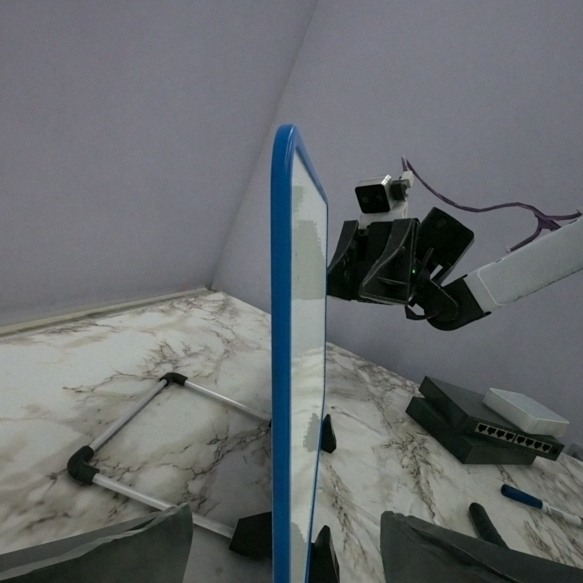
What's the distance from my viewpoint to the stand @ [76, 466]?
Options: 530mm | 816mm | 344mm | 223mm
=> 223mm
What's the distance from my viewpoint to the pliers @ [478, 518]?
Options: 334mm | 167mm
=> 334mm
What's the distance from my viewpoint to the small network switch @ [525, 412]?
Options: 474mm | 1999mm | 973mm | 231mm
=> 474mm
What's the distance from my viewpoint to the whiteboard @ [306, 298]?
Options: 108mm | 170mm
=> 170mm
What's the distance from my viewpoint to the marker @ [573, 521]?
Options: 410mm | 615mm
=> 410mm
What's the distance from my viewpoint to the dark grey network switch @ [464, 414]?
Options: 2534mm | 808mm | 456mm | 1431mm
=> 456mm
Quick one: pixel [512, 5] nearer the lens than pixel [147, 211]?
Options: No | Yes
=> No
